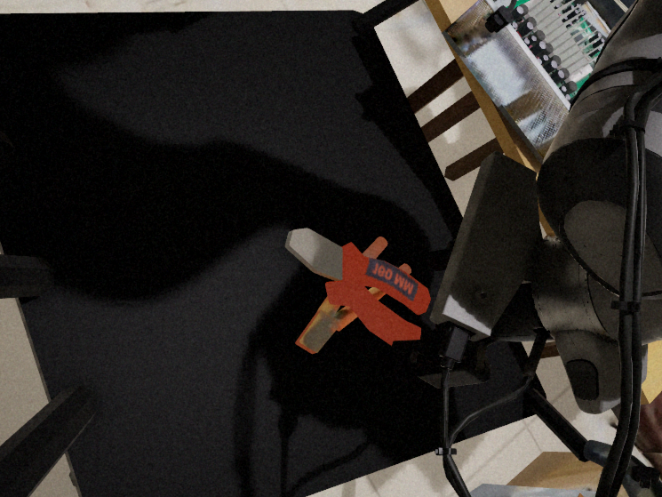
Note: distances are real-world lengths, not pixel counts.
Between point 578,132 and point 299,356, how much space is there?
13.09 inches

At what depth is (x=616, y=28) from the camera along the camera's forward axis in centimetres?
45.1

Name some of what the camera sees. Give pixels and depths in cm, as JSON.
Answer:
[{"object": "cutters", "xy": [317, 340], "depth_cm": 62.3}, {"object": "orange handled pliers", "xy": [346, 258], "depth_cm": 64.4}]

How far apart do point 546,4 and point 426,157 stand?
0.189 meters

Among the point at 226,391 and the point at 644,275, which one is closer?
the point at 644,275

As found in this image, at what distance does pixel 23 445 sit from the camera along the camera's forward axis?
391 mm

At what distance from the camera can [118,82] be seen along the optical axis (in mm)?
613

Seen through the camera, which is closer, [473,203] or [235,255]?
[473,203]

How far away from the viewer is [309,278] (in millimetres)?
647

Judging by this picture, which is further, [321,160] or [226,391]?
[321,160]

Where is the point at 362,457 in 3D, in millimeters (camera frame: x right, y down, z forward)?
(29, 186, 626)

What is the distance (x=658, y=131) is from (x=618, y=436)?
15.5 cm

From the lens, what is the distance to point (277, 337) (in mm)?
619

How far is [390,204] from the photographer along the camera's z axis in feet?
2.322

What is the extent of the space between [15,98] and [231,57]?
0.199 m

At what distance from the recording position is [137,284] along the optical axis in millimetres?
577

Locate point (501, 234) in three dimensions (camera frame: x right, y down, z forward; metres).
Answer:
(0.116, -0.010, 0.477)

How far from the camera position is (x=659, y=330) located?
43.4 cm
